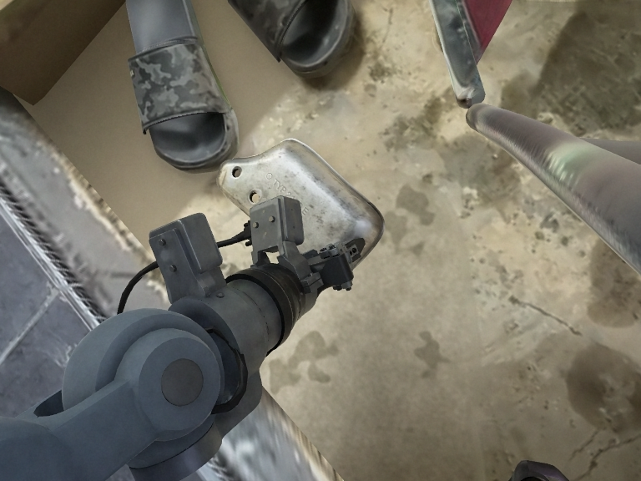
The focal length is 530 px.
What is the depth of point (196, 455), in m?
0.321
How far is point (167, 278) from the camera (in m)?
0.384
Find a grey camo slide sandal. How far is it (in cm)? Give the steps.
Pixel: (192, 138)
Edges: (134, 93), (216, 75)
Apparent span = sqrt((216 - 134)^2 + (93 - 75)^2) = 84 px
Physical span: about 10.3 cm
Depth = focal length * physical span / apparent span = 530 * 10.3 / 84 = 65.0 cm
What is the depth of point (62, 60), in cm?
72.4
